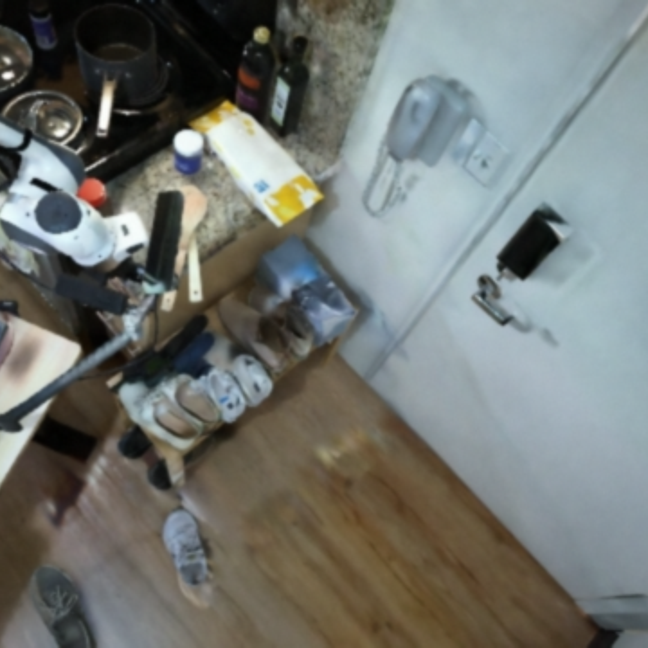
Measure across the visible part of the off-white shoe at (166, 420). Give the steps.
Physical span: about 23.2 cm
Endpoints: (122, 385), (192, 441)
Span in pixels = sqrt((192 - 122)^2 + (441 - 385)^2) = 90 px
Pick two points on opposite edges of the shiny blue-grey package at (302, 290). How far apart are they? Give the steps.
Physical span: about 29.5 cm
Endpoints: (269, 250), (338, 334)
Span in pixels = sqrt((338 - 269)^2 + (334 - 250)^2) = 109 px
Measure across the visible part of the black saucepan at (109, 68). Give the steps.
Physical span: about 16.8 cm
Endpoints: (83, 74), (156, 60)
Span in pixels = sqrt((156 - 83)^2 + (74 - 60)^2) = 74 px
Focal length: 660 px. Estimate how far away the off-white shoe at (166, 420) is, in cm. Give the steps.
Depth = focal length * physical span / span in pixels = 660 * 23.2 / 90 = 170.1 cm
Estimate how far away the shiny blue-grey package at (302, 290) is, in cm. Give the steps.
Depth = focal length * physical span / span in pixels = 660 * 29.5 / 109 = 178.6 cm
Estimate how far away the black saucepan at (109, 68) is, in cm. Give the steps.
Depth = focal length * physical span / span in pixels = 660 * 16.8 / 74 = 149.8 cm
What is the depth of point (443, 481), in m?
2.215
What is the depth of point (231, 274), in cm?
183.0
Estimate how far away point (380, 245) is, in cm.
174.7
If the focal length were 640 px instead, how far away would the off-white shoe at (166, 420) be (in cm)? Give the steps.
Depth = focal length * physical span / span in pixels = 640 * 23.2 / 90 = 165.0 cm
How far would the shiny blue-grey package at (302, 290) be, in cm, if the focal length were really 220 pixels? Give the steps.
Depth = focal length * physical span / span in pixels = 220 * 29.5 / 109 = 59.5 cm
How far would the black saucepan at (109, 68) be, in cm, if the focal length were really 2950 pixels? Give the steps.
Depth = focal length * physical span / span in pixels = 2950 * 16.8 / 74 = 669.7 cm
